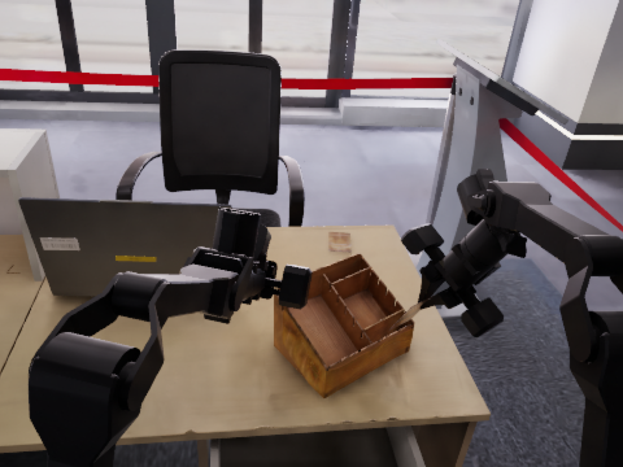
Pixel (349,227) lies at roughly 137.4 cm from the camera.
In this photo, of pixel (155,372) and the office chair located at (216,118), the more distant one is the office chair located at (216,118).
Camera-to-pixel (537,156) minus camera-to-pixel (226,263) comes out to 101.6 cm.
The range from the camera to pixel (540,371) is 203.5 cm.
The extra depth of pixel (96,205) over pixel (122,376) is 51.4 cm.
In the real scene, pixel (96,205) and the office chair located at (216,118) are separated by 107.3 cm, point to point.
